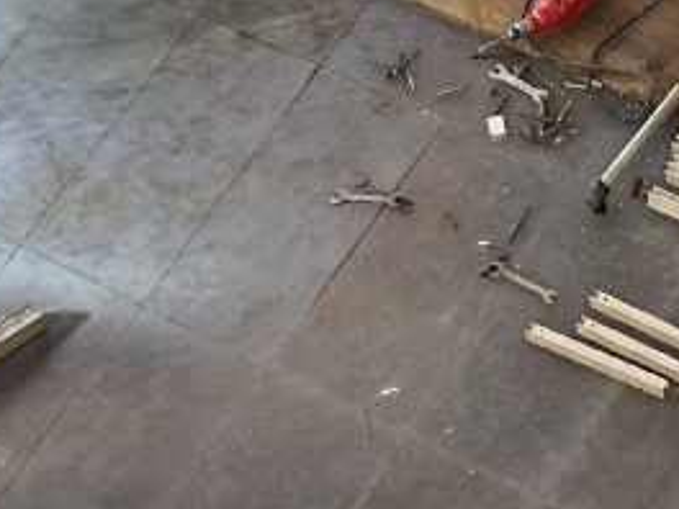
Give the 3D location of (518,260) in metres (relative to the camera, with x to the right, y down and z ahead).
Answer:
(0.331, 0.012, 4.761)

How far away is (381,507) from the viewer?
4.53 meters

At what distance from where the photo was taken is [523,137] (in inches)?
193.24

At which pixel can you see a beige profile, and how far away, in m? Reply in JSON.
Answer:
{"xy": [639, 374], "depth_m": 4.545}

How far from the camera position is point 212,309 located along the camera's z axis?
4820 mm

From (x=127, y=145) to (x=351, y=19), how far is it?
51.2cm

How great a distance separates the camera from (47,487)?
15.336ft

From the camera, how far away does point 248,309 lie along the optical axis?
4806 millimetres

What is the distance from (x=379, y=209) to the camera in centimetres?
487.6

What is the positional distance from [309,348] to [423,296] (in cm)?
23.0

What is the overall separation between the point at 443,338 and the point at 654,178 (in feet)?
1.67

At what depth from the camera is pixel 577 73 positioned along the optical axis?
4.96m

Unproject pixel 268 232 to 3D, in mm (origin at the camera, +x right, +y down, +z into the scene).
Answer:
(-134, -41, 4891)

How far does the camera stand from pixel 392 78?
503.7cm
